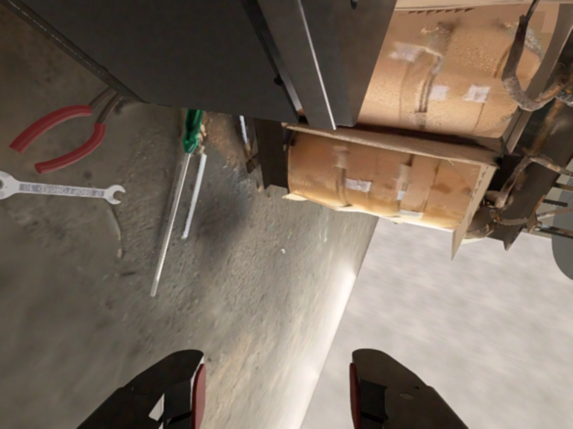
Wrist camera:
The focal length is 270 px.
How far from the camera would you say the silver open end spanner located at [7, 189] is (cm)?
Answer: 34.2 centimetres
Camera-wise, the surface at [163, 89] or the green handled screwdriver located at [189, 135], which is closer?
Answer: the surface at [163, 89]
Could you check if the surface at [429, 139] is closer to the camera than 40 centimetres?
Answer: nope
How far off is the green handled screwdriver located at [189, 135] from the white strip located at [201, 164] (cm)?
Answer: 9.2 centimetres
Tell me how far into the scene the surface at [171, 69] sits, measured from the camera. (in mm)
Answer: 146 millimetres
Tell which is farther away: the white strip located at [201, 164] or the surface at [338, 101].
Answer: the white strip located at [201, 164]
